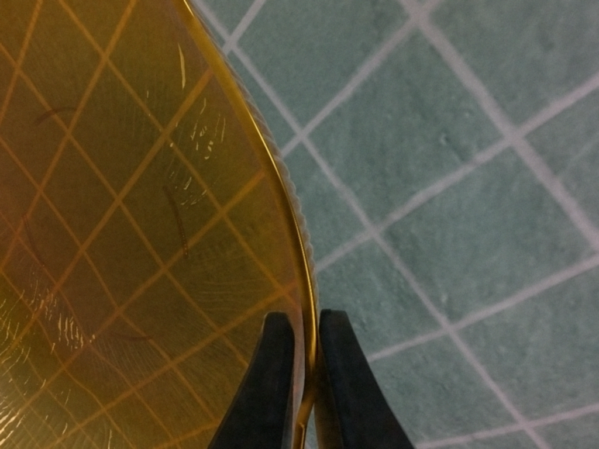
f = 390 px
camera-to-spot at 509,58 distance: 0.094 m.
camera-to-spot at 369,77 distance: 0.111 m.
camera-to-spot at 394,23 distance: 0.103 m.
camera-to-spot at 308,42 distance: 0.117 m.
